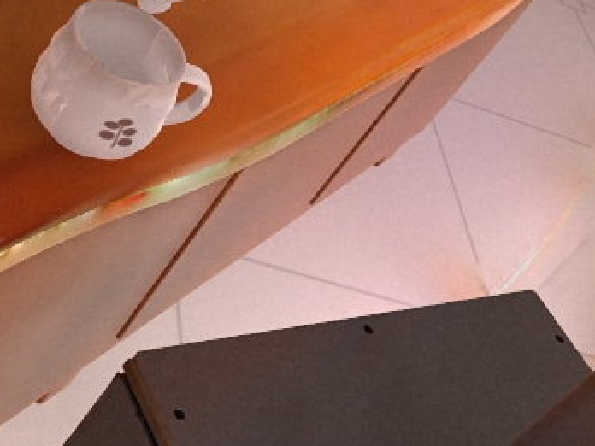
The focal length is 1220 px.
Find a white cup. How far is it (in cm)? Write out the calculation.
Position in the image: (113, 64)
Endpoints: (50, 133), (172, 33)
Apparent size = √((172 - 50)² + (133 - 33)²) = 158 px
Actual size ≈ 10.1 cm
Depth = focal length × actual size / apparent size = 1220 × 10.1 / 158 = 78.0 cm
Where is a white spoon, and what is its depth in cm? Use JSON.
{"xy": [149, 2], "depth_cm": 74.7}
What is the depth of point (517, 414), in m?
1.122
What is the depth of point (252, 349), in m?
1.033
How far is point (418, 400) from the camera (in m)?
1.077
